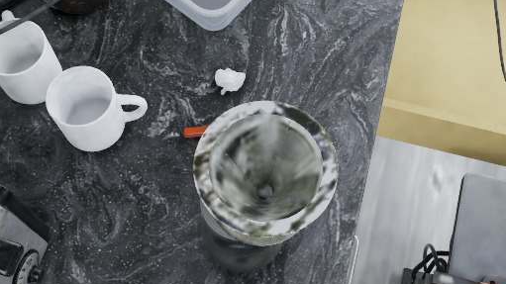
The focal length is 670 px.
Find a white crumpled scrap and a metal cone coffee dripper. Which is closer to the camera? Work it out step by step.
White crumpled scrap: pixel (232, 77), depth: about 87.6 cm
Metal cone coffee dripper: pixel (248, 168), depth: about 61.9 cm
Comparison: 61.9 < 87.6
Answer: metal cone coffee dripper
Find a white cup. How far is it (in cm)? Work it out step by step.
Pixel: (78, 119)
Edges: (59, 73), (120, 134)
Apparent size = sqrt((120 - 59)^2 + (134 - 73)^2) = 86 px
Physical size: about 10.5 cm
Distance = focal length * physical size / apparent size = 670 * 10.5 / 86 = 81.8 cm
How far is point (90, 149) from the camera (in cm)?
82.6
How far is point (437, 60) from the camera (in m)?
1.08
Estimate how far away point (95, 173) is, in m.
0.83
